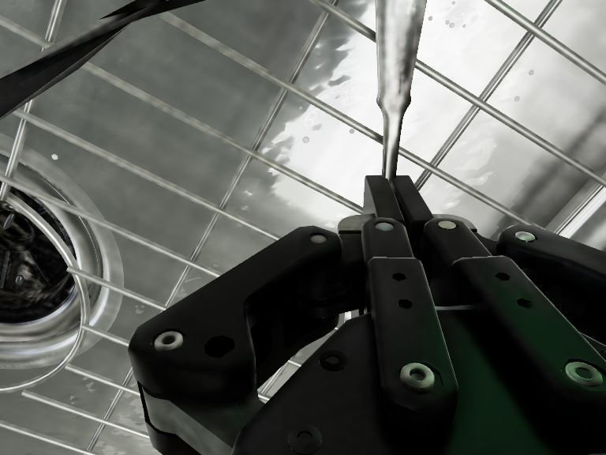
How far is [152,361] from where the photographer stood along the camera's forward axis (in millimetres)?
82

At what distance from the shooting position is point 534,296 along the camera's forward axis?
0.296 feet

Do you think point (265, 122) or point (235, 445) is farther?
point (265, 122)

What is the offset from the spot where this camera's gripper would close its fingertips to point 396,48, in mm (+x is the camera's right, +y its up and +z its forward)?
(-1, 45, -27)

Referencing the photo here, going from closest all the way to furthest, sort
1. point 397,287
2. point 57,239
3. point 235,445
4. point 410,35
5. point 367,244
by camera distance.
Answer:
point 235,445 < point 397,287 < point 367,244 < point 410,35 < point 57,239

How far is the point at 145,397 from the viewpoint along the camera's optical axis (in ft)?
0.288

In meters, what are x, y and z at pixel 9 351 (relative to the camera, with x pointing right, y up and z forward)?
(-0.160, -0.068, 0.255)

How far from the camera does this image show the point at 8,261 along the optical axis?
26.0 cm

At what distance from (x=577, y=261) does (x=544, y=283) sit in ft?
0.062

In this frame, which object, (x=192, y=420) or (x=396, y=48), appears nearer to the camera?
(x=192, y=420)

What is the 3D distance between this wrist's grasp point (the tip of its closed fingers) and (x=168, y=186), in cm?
8.0

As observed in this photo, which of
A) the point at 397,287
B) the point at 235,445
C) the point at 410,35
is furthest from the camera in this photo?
the point at 410,35

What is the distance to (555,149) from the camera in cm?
16.6

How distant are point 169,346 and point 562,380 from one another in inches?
2.56

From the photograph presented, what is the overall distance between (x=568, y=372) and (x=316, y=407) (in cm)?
4.0

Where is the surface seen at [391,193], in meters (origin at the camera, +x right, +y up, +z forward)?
(0.028, 0.011, 0.149)

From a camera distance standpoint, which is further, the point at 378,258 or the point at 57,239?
the point at 57,239

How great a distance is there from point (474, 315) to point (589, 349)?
22 mm

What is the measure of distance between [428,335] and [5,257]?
258 millimetres

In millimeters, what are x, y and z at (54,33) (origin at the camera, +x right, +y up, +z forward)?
(-79, 62, 149)

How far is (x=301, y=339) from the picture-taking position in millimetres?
120

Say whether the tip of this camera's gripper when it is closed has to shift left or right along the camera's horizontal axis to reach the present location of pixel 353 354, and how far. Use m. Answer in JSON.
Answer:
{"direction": "left", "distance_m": 0.020}

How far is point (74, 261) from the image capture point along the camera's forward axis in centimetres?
19.3

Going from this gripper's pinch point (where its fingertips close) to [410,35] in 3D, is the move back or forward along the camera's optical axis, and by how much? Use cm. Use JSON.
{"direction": "back", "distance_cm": 2.8}

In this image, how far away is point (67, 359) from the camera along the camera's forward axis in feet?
0.713

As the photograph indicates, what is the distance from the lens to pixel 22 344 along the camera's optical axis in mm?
257
